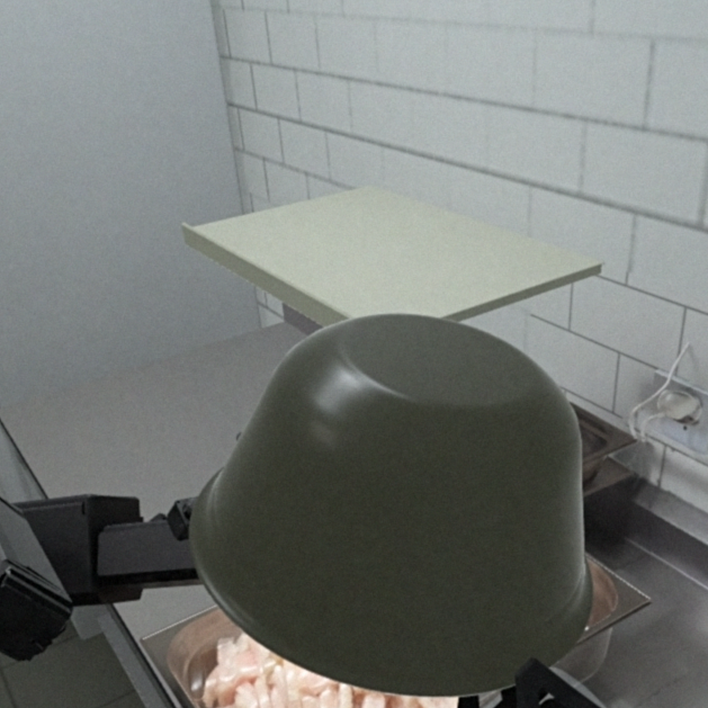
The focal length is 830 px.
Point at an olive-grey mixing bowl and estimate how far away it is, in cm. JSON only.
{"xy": [401, 507], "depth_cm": 41.3}
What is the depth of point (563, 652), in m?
0.480
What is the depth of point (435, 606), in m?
0.427
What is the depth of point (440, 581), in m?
0.424
